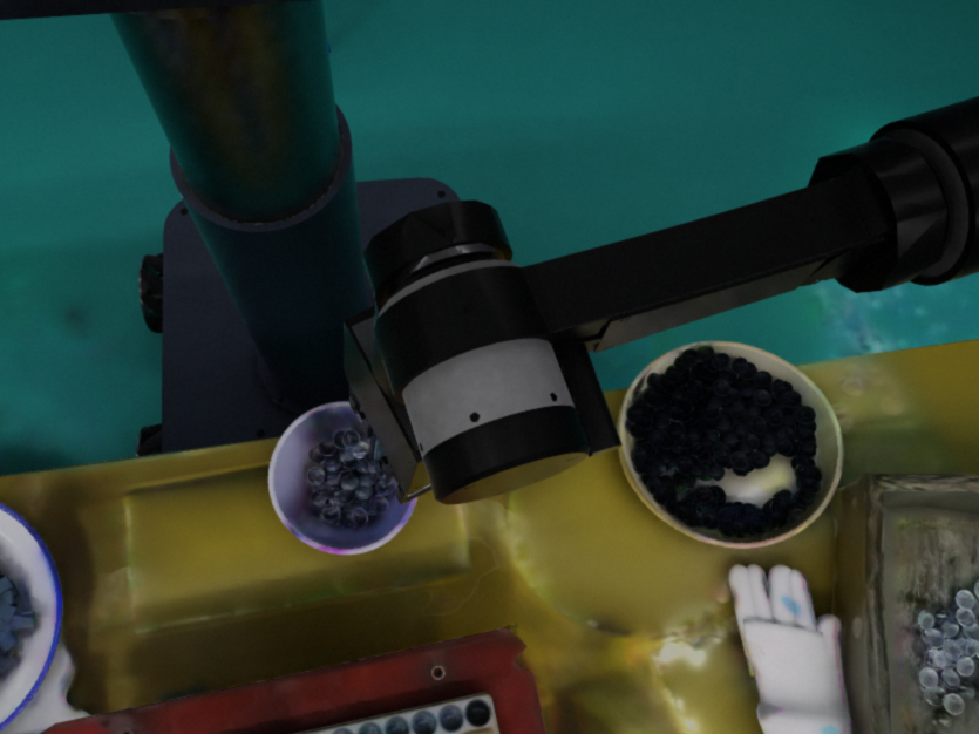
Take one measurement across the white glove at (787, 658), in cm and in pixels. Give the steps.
True size: about 7.3 cm
Endpoints: (748, 667), (840, 647)
Apparent size = sqrt((840 - 748)^2 + (667 - 647)^2) = 94 px
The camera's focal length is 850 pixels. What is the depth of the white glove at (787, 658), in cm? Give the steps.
Distance = focal length * true size / apparent size = 850 * 7.3 / 94 = 66.0 cm
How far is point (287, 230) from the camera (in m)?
0.71
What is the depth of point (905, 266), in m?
0.32
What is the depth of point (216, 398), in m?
1.26
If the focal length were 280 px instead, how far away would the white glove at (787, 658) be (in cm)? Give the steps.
Distance = focal length * true size / apparent size = 280 * 7.3 / 94 = 21.7 cm
